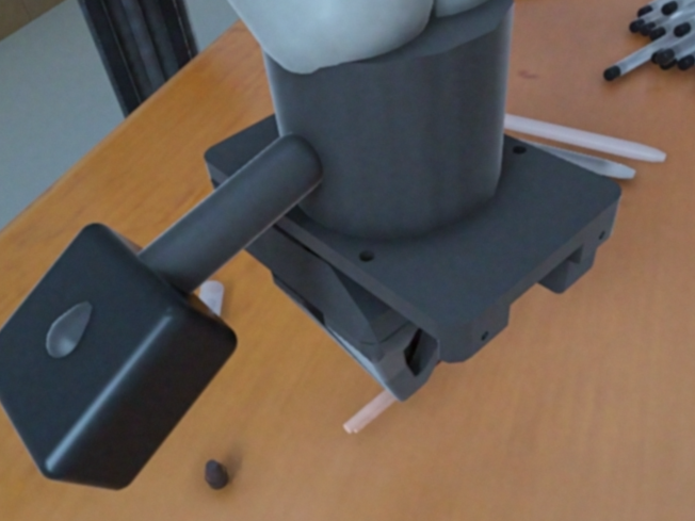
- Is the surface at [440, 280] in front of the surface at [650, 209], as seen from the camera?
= Yes.
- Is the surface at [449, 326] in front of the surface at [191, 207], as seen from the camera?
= Yes.
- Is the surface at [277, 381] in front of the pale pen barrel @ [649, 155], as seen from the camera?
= Yes.
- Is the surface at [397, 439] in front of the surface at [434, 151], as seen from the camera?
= No.
